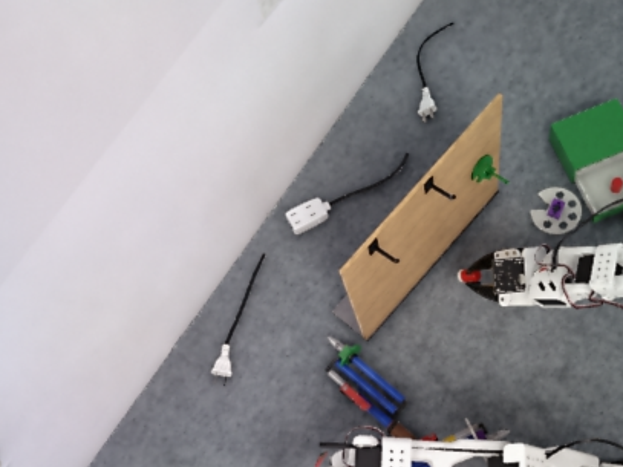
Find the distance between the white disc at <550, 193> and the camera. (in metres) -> Approximately 1.33 m
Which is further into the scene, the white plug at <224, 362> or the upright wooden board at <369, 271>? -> The white plug
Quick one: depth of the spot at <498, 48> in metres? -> Approximately 1.42 m
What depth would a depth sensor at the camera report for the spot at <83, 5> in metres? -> Approximately 0.83 m
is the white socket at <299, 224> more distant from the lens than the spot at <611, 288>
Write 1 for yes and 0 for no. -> 1
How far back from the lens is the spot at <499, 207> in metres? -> Approximately 1.34 m
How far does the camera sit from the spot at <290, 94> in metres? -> Approximately 1.25 m
